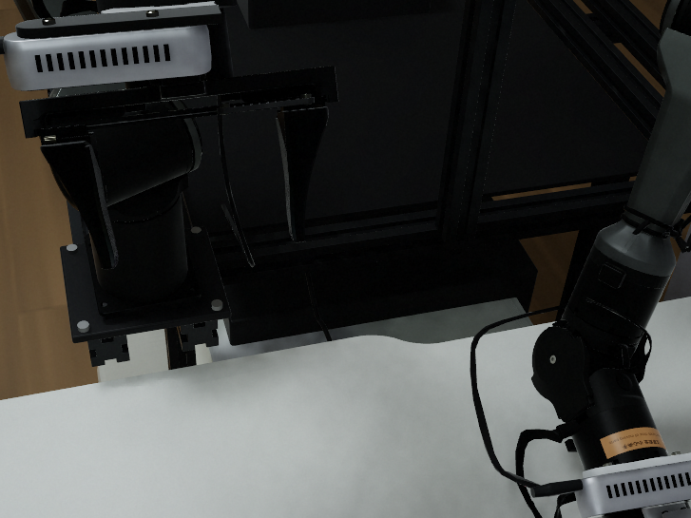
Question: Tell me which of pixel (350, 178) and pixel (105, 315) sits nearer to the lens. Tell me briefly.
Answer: Pixel (105, 315) sits closer.

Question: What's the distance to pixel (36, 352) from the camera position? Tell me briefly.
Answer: It's about 1.853 metres away.

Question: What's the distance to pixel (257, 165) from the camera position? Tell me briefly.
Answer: That's 1.015 metres.

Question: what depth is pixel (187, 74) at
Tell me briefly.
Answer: It's about 0.463 metres away.

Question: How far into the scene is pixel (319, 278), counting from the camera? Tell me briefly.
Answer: Maybe 1.250 metres.

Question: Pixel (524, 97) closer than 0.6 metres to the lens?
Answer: no

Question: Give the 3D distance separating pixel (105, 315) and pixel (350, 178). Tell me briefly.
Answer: I'd say 0.315 metres.

